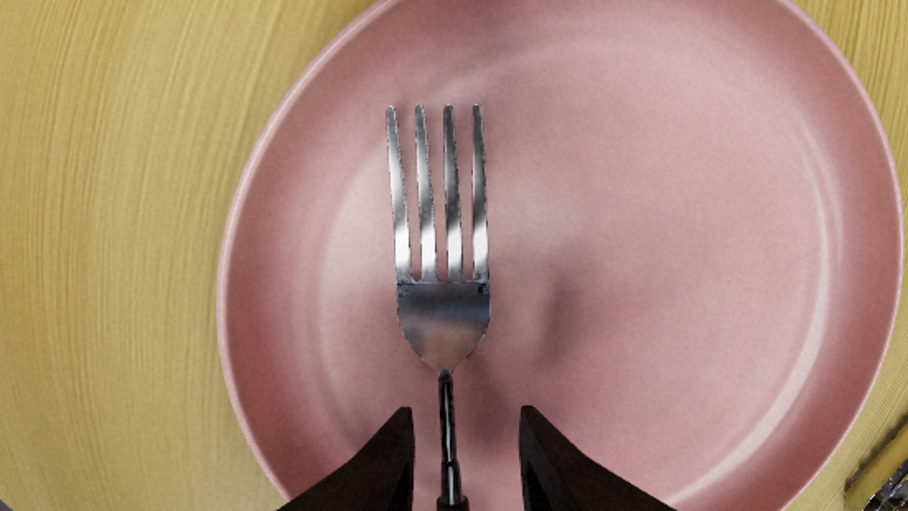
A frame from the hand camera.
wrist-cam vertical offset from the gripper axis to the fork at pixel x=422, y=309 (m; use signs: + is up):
0.029
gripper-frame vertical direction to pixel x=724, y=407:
down
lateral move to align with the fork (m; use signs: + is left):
0.011
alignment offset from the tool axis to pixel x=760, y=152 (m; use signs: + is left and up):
(-0.090, 0.072)
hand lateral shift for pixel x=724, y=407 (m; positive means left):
-0.093
